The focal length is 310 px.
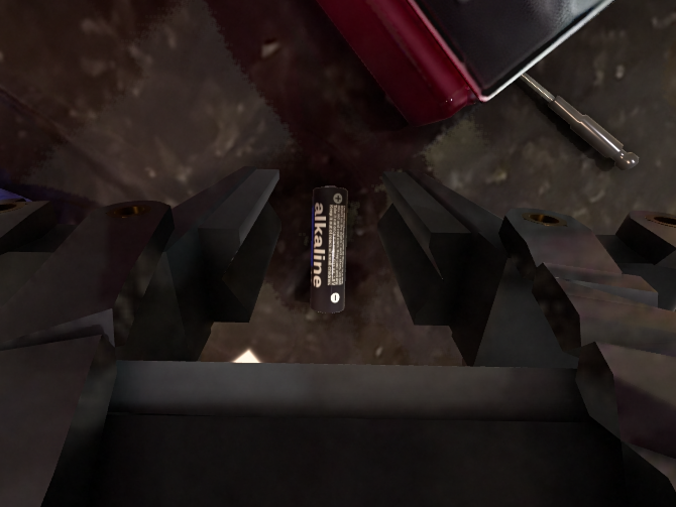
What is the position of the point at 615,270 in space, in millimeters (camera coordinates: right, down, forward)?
(32, 2, 37)

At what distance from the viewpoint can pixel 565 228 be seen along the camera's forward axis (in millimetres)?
46

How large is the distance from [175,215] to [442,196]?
0.06m

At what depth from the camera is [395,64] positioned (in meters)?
0.10

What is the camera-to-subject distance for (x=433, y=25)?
93mm

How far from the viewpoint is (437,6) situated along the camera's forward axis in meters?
0.09

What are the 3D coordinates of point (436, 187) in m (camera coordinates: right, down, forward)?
(0.026, -0.017, 0.083)

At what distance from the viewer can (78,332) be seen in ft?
0.08

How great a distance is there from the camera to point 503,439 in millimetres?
21

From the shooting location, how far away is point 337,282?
0.396ft

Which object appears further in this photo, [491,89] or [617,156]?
[617,156]

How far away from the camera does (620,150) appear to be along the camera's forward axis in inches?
5.05

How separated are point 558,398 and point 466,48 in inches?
4.00

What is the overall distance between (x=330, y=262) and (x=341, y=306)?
19 millimetres

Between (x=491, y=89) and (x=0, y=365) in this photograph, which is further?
(x=491, y=89)

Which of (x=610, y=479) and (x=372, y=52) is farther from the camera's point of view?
(x=372, y=52)

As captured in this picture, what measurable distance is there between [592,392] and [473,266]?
35 mm
